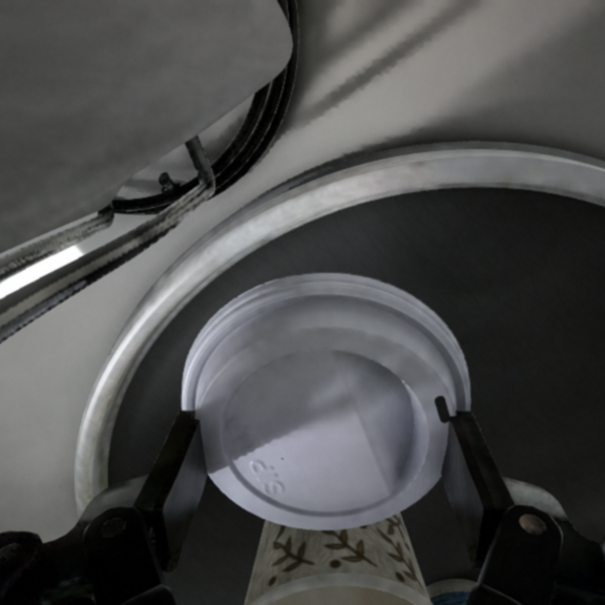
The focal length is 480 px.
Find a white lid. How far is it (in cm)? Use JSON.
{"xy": [306, 374], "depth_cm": 13.1}
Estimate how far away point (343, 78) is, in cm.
22.8
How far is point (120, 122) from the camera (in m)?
0.09
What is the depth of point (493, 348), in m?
0.27
